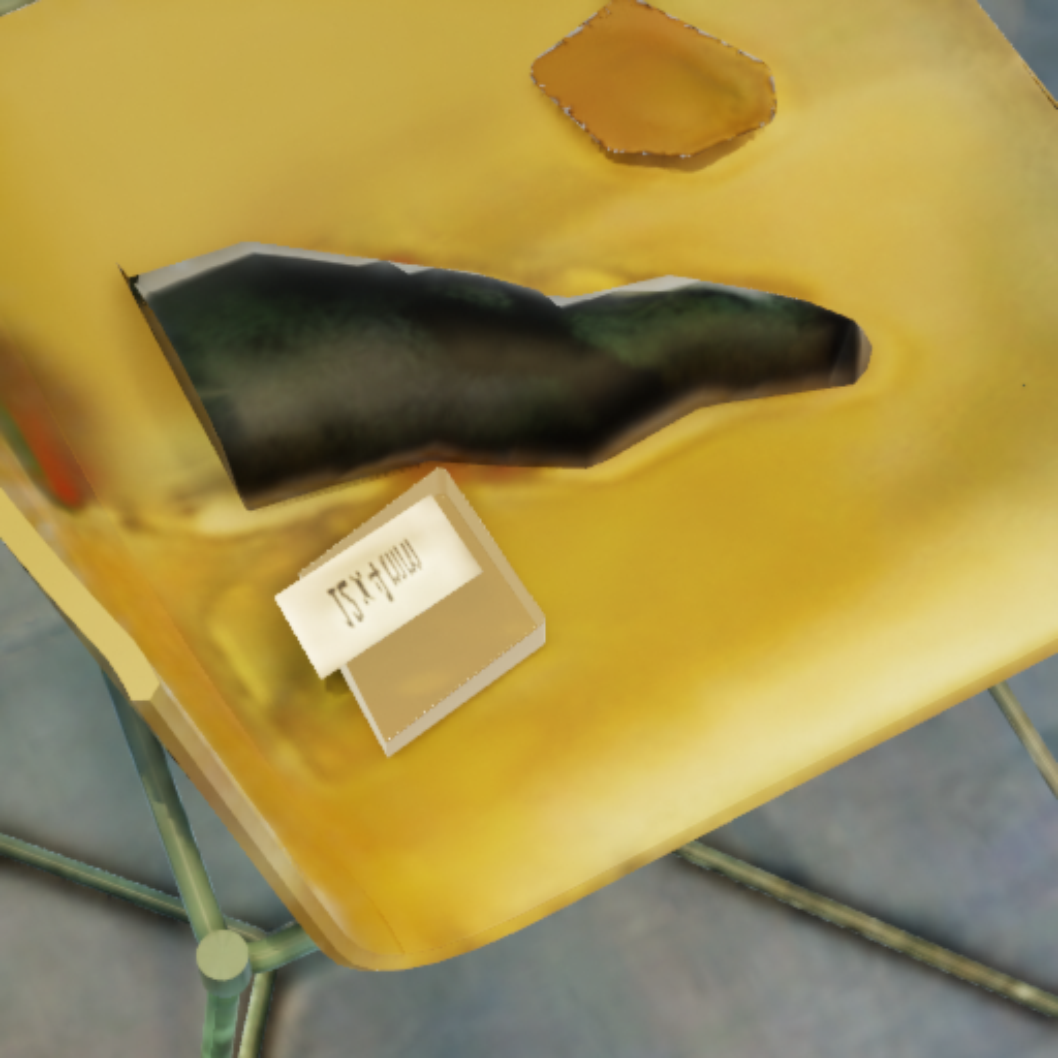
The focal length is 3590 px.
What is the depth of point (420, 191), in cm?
135.7
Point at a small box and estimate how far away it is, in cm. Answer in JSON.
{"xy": [406, 585], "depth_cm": 125.3}
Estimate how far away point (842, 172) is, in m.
1.360
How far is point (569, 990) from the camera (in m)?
1.970
